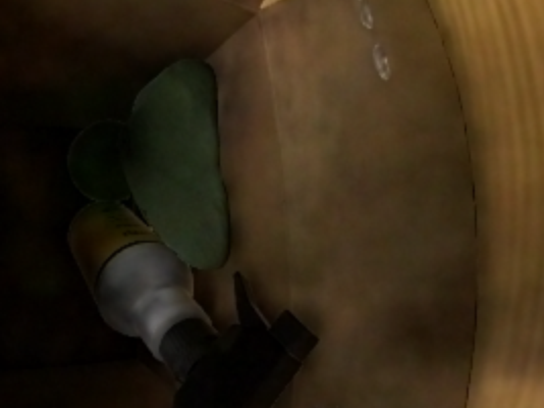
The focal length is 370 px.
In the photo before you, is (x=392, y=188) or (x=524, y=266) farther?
(x=392, y=188)

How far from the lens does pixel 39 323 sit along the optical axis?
0.907 feet

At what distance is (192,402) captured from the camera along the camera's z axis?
0.142 meters

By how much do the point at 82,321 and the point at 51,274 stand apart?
54mm

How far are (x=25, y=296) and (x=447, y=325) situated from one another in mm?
321

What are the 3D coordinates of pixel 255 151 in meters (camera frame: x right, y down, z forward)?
(-0.008, -0.026, 0.188)

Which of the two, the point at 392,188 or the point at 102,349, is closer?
the point at 392,188

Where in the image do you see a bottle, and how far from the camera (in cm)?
(117, 243), 22.0 cm

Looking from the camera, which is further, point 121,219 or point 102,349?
point 102,349

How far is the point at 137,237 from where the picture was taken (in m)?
0.227

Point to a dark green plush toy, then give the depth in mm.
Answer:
(192,198), 205 mm

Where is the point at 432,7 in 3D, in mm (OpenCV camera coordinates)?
(65, -72, 121)

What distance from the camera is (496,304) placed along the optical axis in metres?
0.106

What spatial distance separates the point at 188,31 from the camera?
19.1 centimetres

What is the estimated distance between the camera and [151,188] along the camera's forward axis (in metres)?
0.215

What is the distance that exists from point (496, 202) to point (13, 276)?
34.4cm

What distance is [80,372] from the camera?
276 millimetres

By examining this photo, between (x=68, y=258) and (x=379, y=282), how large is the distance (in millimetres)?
283

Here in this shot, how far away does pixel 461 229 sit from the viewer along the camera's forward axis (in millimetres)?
112
